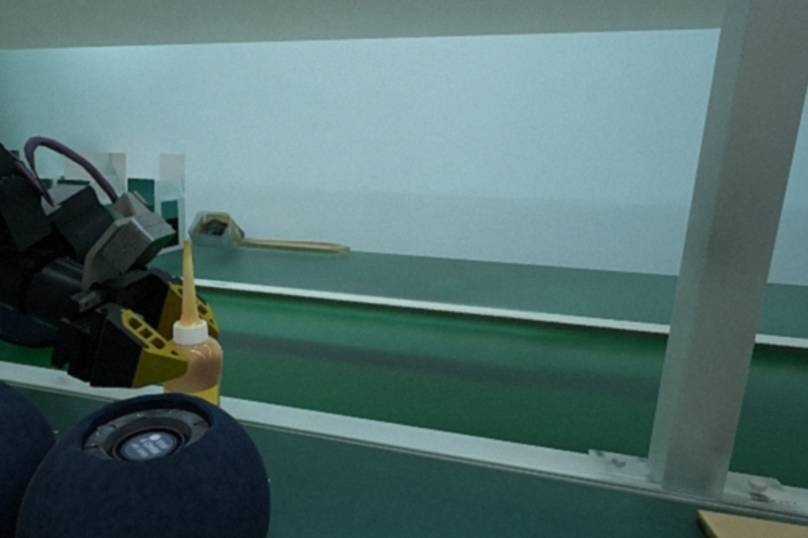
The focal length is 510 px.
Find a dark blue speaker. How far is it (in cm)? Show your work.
Location: (163, 491)
Opposite edges: (17, 519), (269, 519)
Apparent span = 269 - 17 = 252 px
Physical span ≈ 12.0 cm
Distance = focal length · physical span / apparent span = 510 · 12.0 / 252 = 24.3 cm
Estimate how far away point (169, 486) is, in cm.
23.8
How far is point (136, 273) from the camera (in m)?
0.45
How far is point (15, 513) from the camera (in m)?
0.28
